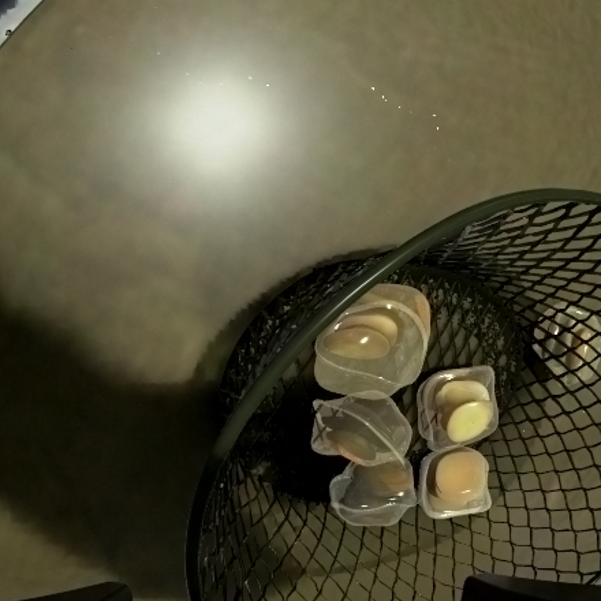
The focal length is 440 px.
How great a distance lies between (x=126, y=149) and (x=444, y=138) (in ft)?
0.461

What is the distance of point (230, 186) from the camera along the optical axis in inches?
6.78

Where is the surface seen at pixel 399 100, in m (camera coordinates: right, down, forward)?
(0.045, -0.089, 0.181)

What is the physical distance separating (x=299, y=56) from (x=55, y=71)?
0.102m

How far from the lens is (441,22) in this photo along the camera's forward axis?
0.583 ft

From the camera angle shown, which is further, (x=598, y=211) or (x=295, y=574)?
(x=295, y=574)

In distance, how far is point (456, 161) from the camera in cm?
19.4

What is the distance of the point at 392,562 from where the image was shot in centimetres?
23.9

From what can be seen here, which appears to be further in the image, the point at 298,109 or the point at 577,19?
the point at 577,19

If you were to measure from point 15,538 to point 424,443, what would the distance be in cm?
22.8

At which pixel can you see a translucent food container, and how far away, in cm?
(443, 473), 19.4 cm

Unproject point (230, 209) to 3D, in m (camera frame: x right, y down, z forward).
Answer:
(-0.028, -0.037, 0.174)

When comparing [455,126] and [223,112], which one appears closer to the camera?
[223,112]

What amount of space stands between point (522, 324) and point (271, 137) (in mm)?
163

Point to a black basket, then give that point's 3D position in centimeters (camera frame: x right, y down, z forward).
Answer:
(379,269), at (1.4, -0.5, 7.8)

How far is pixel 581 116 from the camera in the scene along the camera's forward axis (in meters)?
0.207

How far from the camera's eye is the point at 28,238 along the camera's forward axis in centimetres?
15.6

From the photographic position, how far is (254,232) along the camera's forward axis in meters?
0.178

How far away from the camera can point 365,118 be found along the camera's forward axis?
0.179 meters
